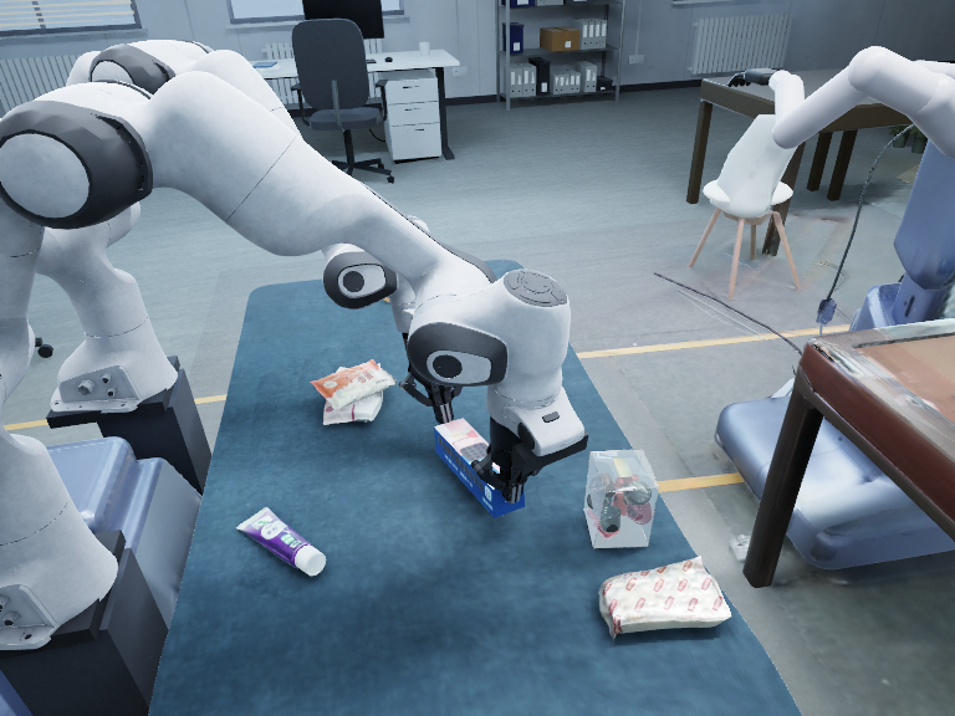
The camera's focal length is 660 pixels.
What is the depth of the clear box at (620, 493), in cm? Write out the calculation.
Real span ≈ 13.8 cm
Endpoints: (618, 450), (623, 548)
Span in the image = √((623 − 618)² + (548 − 450)²) = 98 px
Depth = focal length × real span ÷ span in the image = 660 × 13.8 ÷ 98 = 92.9 cm
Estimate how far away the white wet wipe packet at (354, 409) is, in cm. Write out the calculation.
Real span ≈ 10.7 cm
Endpoints: (323, 414), (381, 405)
Span in the image = √((381 − 323)² + (414 − 405)²) = 59 px
Depth = focal length × real span ÷ span in the image = 660 × 10.7 ÷ 59 = 119.7 cm
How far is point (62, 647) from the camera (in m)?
0.83
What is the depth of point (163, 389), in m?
1.27
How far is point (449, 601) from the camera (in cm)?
86.8
